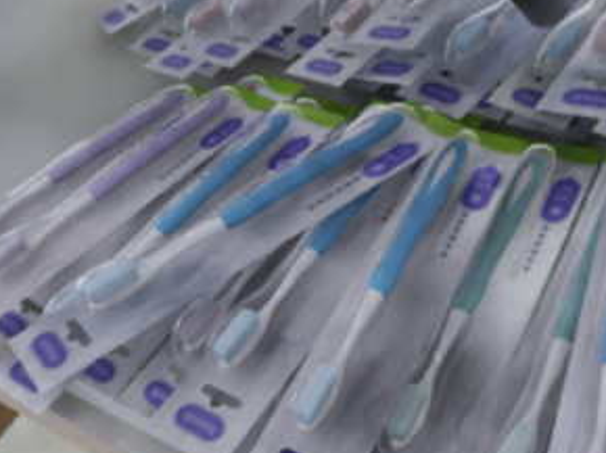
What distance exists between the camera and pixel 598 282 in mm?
359

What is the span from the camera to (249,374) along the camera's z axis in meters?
0.361

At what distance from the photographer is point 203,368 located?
1.209ft

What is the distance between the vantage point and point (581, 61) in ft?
1.446

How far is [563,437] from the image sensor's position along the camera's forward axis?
0.308 m

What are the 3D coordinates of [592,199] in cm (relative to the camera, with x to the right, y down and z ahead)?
(14.1, -1.2, 41.8)

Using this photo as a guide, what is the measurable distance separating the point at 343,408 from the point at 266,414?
0.051 metres

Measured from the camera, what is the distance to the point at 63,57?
0.644 metres

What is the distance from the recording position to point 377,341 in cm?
36.0

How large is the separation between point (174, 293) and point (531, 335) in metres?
0.163

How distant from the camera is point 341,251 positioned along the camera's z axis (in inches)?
15.99

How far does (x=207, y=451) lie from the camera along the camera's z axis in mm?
335

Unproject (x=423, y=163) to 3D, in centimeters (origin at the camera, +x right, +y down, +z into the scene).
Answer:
(6.1, -3.1, 43.8)

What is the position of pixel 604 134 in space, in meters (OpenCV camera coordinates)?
(0.156, -0.046, 0.447)
